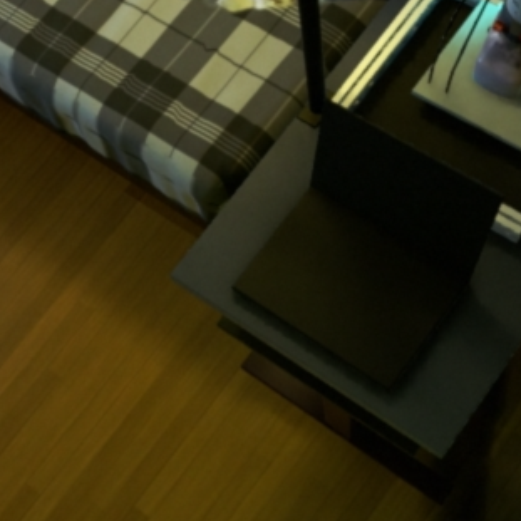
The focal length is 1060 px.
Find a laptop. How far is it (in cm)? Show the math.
Position in the image: (381, 278)
Edges: (313, 343), (419, 149)
Size in the image = √((419 − 313)² + (343 − 149)²) = 221 px
Real size ≈ 40.6 cm
Depth = focal length × real size ÷ size in the image = 1060 × 40.6 ÷ 221 = 194.7 cm
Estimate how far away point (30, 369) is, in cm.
305.1
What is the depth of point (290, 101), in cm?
251.8
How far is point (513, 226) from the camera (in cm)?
196.4
